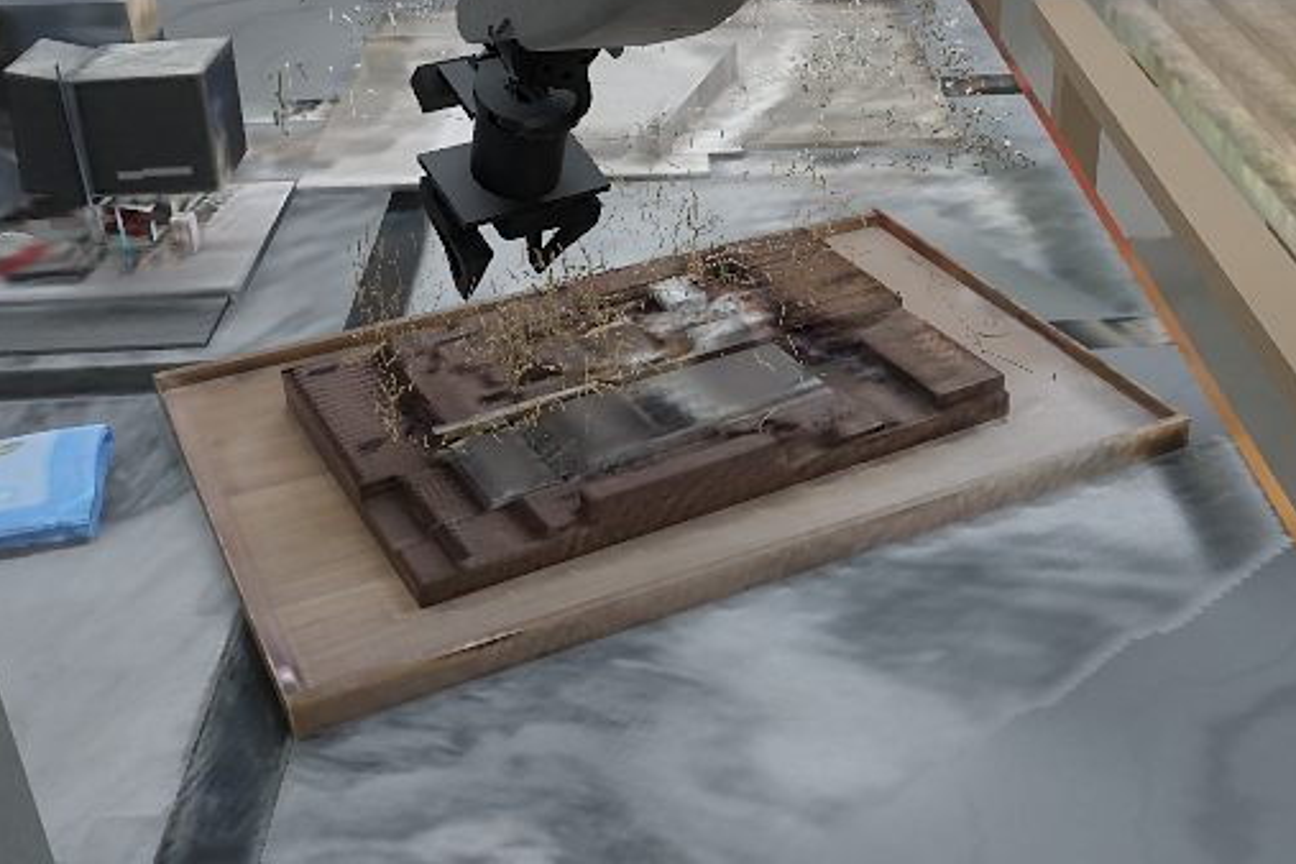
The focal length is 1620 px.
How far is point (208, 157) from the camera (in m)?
1.299
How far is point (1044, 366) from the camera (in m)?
1.217
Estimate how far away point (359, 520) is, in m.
1.047
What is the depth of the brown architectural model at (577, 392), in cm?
120.9
